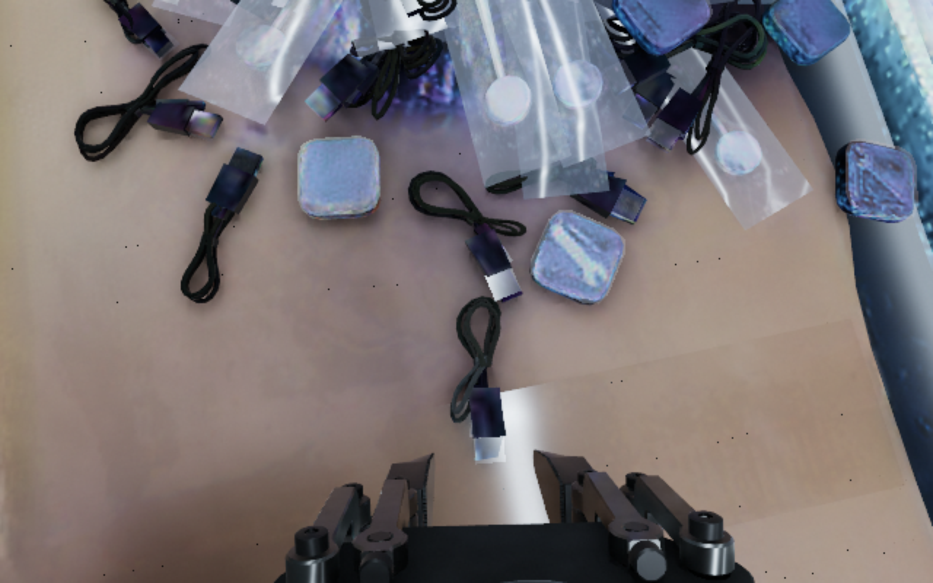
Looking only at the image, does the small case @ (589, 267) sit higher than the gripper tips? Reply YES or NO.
YES.
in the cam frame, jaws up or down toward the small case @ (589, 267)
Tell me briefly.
Needs to go up.
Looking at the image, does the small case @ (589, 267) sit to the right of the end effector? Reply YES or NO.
YES
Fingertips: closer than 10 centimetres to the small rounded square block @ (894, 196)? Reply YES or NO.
NO
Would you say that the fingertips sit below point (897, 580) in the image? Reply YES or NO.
NO.
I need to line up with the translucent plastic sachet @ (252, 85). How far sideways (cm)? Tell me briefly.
Estimate: 10 centimetres to the left.
